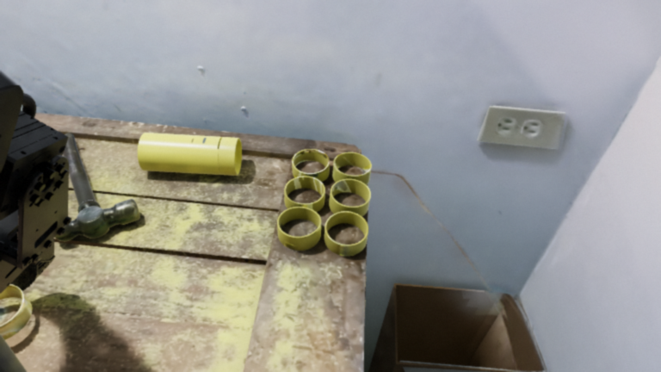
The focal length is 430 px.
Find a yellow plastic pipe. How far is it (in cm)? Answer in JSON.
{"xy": [194, 160], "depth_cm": 55.5}
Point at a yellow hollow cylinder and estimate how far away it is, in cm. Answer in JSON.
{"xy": [227, 164], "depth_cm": 55.7}
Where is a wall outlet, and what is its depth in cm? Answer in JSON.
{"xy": [516, 127], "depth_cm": 68.3}
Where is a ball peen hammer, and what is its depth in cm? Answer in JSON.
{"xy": [85, 224], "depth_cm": 47.9}
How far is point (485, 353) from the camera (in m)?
1.062
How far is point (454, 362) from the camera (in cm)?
116.8
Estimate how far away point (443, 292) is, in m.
0.951
